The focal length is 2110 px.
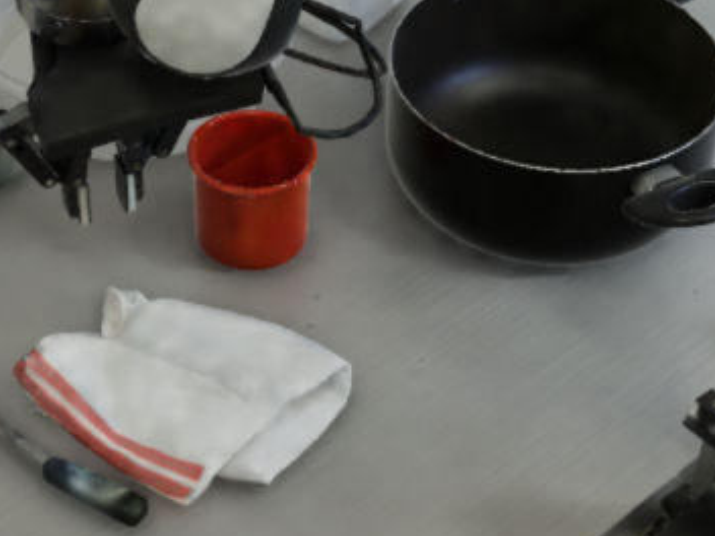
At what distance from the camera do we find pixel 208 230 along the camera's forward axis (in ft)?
4.821

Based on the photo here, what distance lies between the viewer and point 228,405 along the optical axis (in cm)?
134.0

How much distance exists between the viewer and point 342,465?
135.1 centimetres

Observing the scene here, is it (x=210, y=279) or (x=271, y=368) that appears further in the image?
(x=210, y=279)

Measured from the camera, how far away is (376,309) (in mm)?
1461

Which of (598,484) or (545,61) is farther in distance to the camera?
(545,61)

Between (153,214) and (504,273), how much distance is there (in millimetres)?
258

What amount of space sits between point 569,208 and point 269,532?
31.4 centimetres

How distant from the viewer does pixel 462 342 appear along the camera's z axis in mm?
1440

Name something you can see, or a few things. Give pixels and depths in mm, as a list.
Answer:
- red mug (232, 197): 1435 mm
- black pot (586, 102): 1634 mm
- red striped white towel (149, 419): 1340 mm

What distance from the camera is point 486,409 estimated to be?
139.4 centimetres

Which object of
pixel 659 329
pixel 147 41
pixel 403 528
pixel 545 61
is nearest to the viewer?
pixel 147 41

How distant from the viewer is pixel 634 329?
1.456m

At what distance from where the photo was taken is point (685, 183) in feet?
4.597

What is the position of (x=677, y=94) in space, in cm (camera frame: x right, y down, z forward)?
(24.2, -13.1, 159.7)

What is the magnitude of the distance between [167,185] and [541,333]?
0.996 ft

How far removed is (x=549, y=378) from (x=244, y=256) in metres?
0.229

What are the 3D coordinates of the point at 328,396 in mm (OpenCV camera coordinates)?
(-19, 85, 1382)
